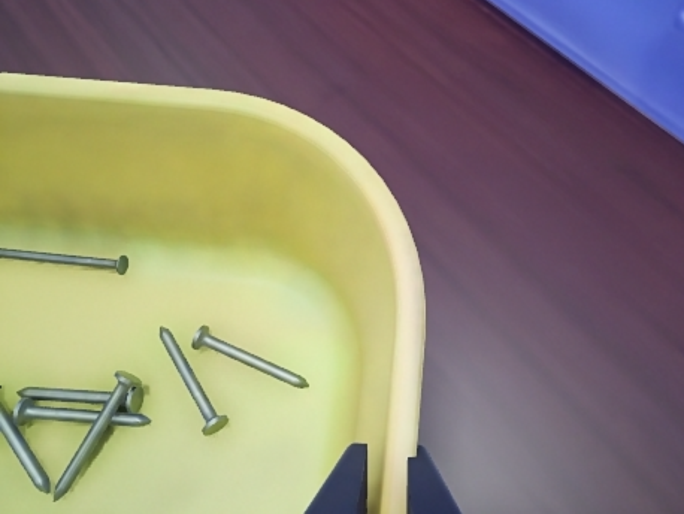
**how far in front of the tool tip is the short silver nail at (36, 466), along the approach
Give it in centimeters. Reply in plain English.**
The forward distance from the fingertips along the approach axis to the short silver nail at (36, 466) is 3.4 cm.

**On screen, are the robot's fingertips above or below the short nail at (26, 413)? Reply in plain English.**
In the photo, the robot's fingertips are below the short nail at (26, 413).

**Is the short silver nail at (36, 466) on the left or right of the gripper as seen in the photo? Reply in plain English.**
To center on the short silver nail at (36, 466), the arm must translate left.

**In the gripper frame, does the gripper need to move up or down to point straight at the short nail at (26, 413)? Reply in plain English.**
To aim directly at the short nail at (26, 413), the end effector must shift, in its own frame, down.

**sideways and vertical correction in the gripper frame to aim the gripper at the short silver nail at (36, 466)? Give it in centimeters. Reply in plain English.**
To center the short silver nail at (36, 466) on the tool axis, the gripper moves 9.3 cm to the left and 3.4 cm down.

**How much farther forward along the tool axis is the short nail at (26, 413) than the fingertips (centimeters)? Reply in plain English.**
Ignoring sideways offset, the short nail at (26, 413) is ahead of the fingertips along the approach axis by 4.2 cm.

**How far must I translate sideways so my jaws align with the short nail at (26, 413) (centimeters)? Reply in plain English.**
Relative to the jaws, the side-to-side position of the short nail at (26, 413) is 9.8 cm to the left.

